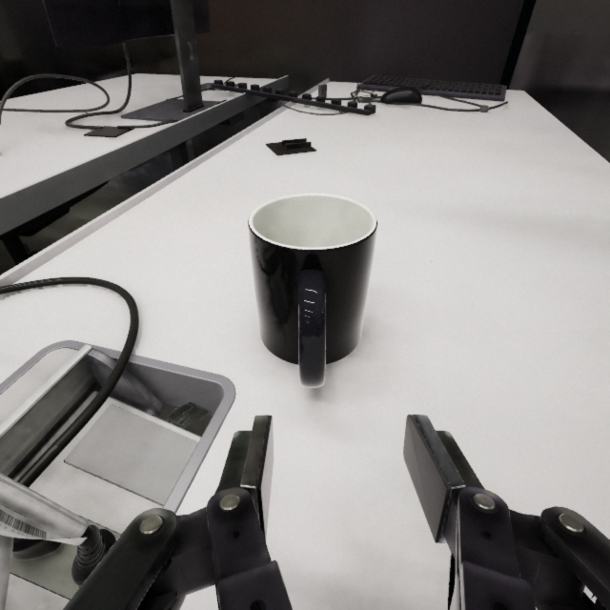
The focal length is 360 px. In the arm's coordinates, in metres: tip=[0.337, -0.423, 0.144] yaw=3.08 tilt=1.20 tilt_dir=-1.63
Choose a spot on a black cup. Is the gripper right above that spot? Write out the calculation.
Black cup: pixel (314, 242)
Spot straight below the gripper: (329, 503)
Error right in the picture ≈ -0.007 m
Error up in the picture ≈ 0.171 m
Picture right, in the arm's axes = (cos(yaw), sin(yaw)) = (cos(3.08), sin(3.08)) = (-0.998, 0.062)
Picture up, in the arm's axes = (-sin(yaw), cos(yaw)) = (-0.062, -0.998)
Move = error right × picture right + error up × picture up = -0.007 × (-0.998, 0.062) + 0.171 × (-0.062, -0.998) = (-0.004, -0.171) m
Target = tip + move = (0.337, -0.423) + (-0.004, -0.171) = (0.333, -0.594) m
Distance to move = √((-0.004)² + (-0.171)²) = 0.171 m
Lined up (within 0.02 m)? 0.171 ≥ 0.02, so no
